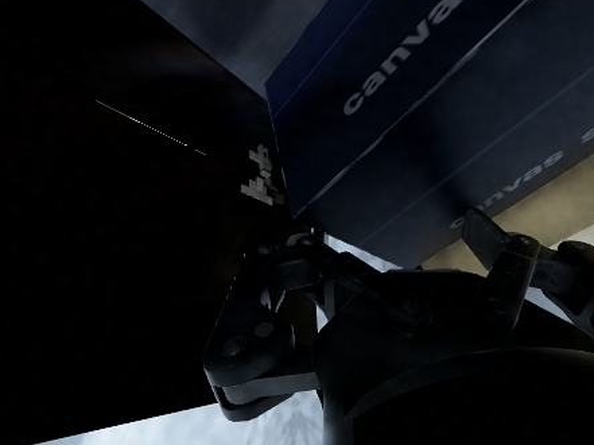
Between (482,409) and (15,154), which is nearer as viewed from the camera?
(482,409)

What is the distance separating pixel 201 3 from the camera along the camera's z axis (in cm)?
50.1

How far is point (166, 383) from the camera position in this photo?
0.904ft

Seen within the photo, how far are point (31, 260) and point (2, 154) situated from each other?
96 millimetres

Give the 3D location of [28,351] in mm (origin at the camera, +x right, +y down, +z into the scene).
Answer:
(-189, 96, 234)

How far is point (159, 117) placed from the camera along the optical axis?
0.374 m

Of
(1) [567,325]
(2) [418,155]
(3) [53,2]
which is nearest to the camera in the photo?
(1) [567,325]

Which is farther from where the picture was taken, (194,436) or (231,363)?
(194,436)

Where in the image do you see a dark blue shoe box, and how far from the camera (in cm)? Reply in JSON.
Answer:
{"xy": [468, 149], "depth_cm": 10.1}

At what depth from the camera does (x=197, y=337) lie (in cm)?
30.8

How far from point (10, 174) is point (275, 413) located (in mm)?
543

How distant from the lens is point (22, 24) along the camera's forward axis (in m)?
0.317

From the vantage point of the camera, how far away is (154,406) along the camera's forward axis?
0.865 ft

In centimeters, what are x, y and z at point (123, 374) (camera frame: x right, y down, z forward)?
(-14.2, 13.4, 26.0)

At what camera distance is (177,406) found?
0.898ft

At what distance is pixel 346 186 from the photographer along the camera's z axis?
0.109 metres

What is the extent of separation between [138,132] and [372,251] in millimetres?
335

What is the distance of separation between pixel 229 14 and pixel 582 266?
0.643m
